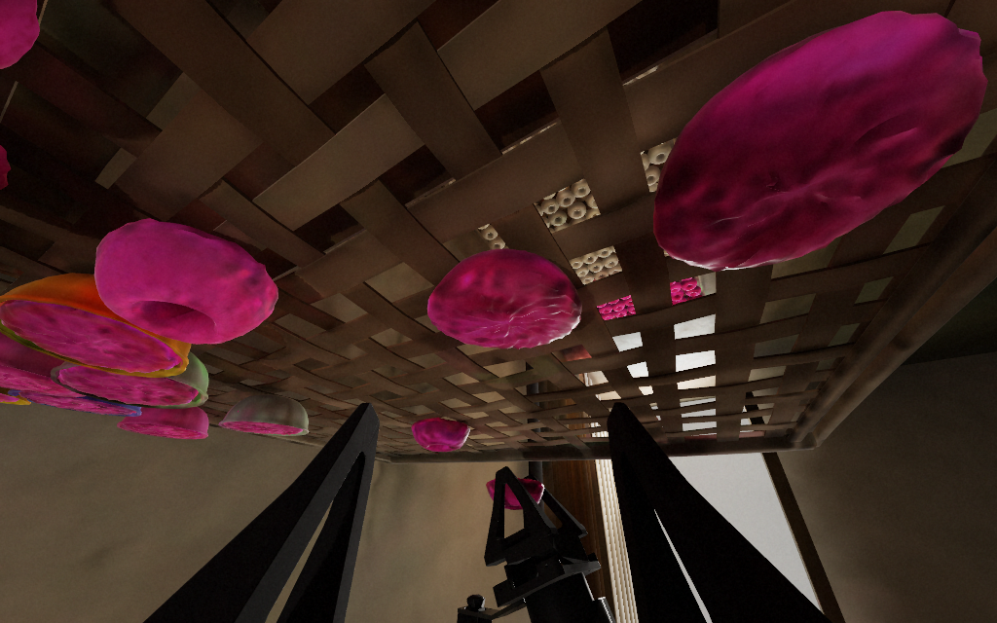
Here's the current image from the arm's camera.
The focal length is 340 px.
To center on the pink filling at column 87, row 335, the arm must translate left.
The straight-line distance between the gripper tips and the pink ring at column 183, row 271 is 0.118m.
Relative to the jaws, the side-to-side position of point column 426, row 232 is 0.025m to the left.
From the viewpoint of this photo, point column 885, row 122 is 0.067m away.
